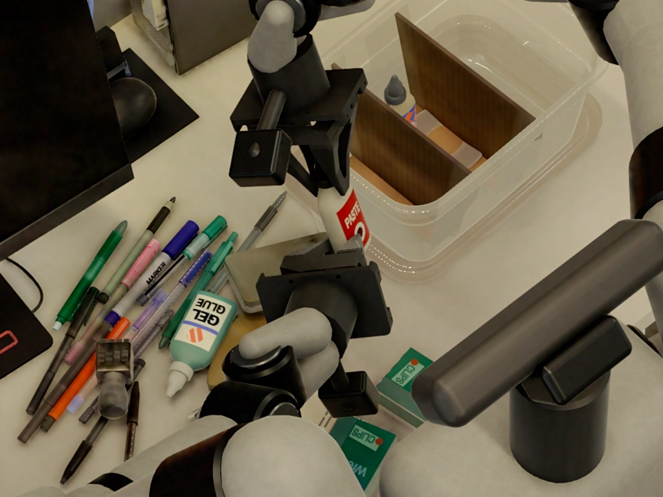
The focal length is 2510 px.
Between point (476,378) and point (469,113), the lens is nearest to point (476,378).
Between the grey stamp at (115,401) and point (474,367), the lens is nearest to point (474,367).
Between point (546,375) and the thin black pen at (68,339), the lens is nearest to point (546,375).
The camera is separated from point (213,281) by 7.6 feet.
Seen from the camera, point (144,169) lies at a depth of 7.8 feet.
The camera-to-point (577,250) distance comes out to 7.6 feet.
